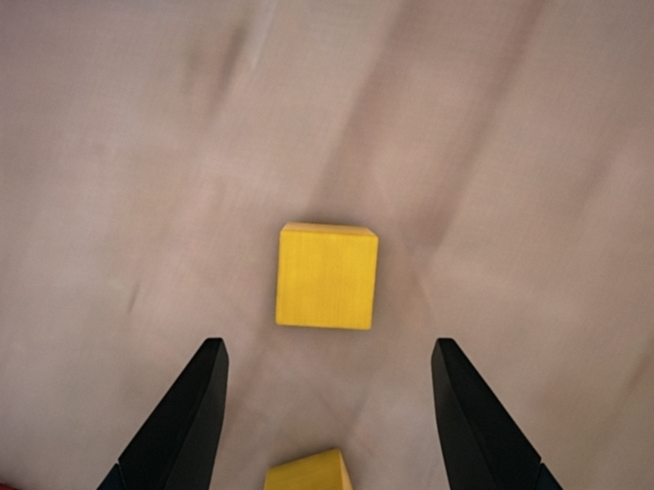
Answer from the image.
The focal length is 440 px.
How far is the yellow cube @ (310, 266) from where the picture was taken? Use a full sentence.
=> From the lens, the yellow cube @ (310, 266) is about 134 millimeters away.
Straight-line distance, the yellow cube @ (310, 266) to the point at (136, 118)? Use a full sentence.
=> distance from the yellow cube @ (310, 266) to the point at (136, 118) is roughly 83 millimeters
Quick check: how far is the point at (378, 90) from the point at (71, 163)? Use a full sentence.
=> The distance from the point at (378, 90) to the point at (71, 163) is 112 millimeters.
